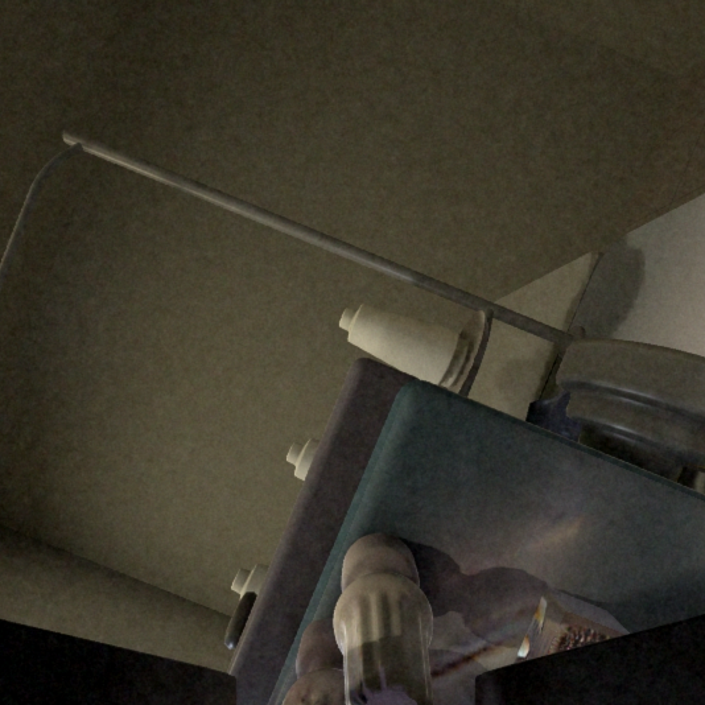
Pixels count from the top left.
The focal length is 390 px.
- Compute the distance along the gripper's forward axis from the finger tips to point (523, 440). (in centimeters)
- 4.9 cm forward.
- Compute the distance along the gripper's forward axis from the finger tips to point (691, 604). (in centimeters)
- 4.8 cm forward.
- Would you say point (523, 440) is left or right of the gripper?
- Right, judging by the image.
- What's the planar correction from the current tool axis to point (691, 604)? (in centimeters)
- Move the gripper 10.4 cm to the right and 1.1 cm down.
